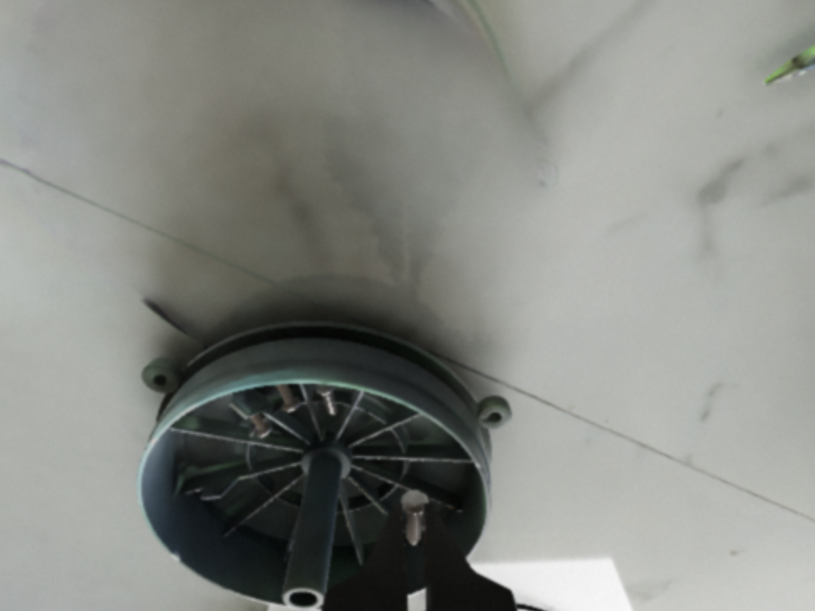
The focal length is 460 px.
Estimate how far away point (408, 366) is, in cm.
13.1
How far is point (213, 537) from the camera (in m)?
0.166
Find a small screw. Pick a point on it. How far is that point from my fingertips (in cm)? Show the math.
Where the fingertips would meet: at (414, 512), depth ≈ 10.8 cm
Small screw: at (413, 529), depth ≈ 10.6 cm
Forward = object depth - fingertip depth = 10.6 - 10.8 = -0.2 cm
Right of the fingertips ≈ 0.0 cm
Down from the fingertips ≈ 0.3 cm
Straight-line distance = √(forward² + right² + down²) = √((-0.2)² + 0.0² + 0.3²) = 0.4 cm
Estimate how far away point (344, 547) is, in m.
0.183
